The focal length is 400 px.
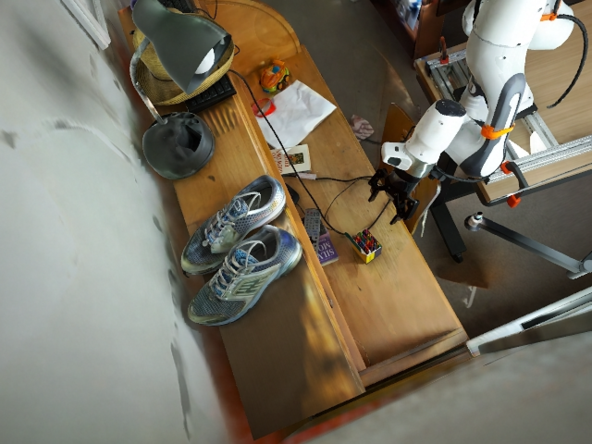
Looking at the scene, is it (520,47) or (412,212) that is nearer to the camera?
(520,47)

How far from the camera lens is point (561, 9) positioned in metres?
0.932

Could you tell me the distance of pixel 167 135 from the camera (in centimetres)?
91.8

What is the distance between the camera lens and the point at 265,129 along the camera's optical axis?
4.885ft

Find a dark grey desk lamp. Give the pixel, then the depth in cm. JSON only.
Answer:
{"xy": [191, 58], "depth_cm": 61.1}

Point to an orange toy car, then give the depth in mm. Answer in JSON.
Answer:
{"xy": [277, 72], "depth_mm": 1516}

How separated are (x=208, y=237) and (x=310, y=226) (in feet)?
1.507

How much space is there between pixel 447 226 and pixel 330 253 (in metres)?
0.903

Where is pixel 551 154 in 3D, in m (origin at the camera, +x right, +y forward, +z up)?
(0.792, 1.239, 0.208)

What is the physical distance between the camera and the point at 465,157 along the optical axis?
3.031 ft

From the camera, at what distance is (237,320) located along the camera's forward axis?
0.818m

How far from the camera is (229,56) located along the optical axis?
1.087 metres

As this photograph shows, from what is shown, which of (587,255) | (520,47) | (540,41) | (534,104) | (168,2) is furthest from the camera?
(534,104)

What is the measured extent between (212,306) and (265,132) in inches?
33.65

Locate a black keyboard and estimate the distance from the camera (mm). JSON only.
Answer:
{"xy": [194, 106], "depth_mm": 1021}

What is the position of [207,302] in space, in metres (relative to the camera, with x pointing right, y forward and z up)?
(-0.175, 0.795, -0.161)

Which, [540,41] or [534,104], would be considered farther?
[534,104]

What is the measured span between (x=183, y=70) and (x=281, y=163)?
798 mm

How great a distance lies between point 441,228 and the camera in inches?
73.70

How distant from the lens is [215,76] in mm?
1022
